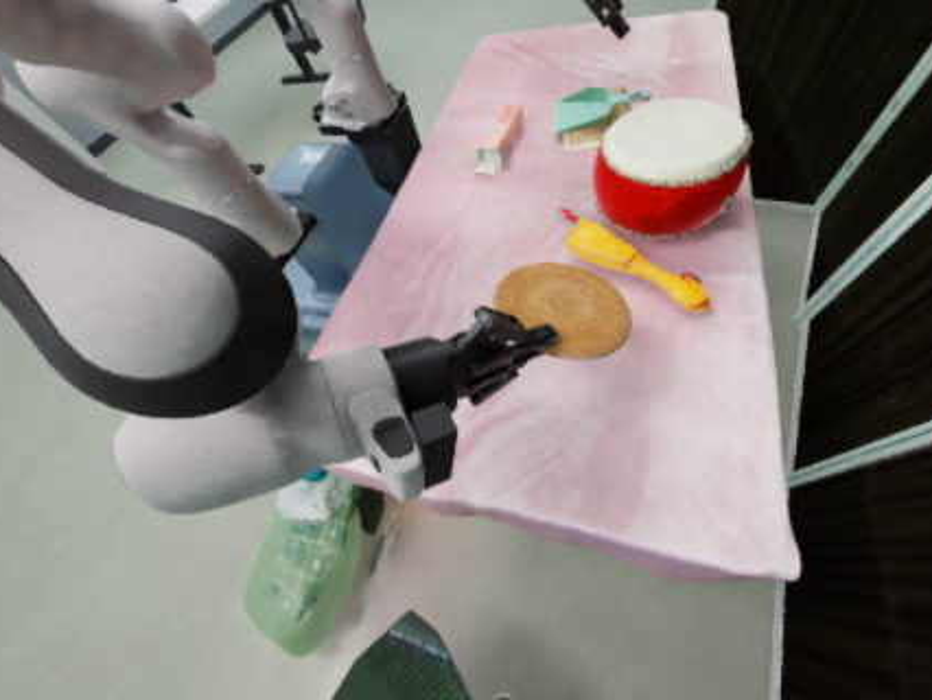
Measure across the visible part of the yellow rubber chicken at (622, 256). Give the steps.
Real size ≈ 23.9 cm
Edges: (571, 231), (710, 301)
Apparent size = √((710 − 571)² + (301 − 231)²) = 156 px
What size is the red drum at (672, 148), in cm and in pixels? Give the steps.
Real size ≈ 23.0 cm
Edges: (672, 98), (672, 238)
Apparent size = 238 − 98 = 140 px
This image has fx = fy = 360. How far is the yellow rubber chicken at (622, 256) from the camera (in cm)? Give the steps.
Depth = focal length × real size ÷ apparent size = 360 × 23.9 ÷ 156 = 55.2 cm
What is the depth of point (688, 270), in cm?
58.4
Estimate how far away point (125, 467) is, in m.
0.222
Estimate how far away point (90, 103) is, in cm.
51.3
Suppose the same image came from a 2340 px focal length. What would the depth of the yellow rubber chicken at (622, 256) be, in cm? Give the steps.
Depth = focal length × real size ÷ apparent size = 2340 × 23.9 ÷ 156 = 358.5 cm
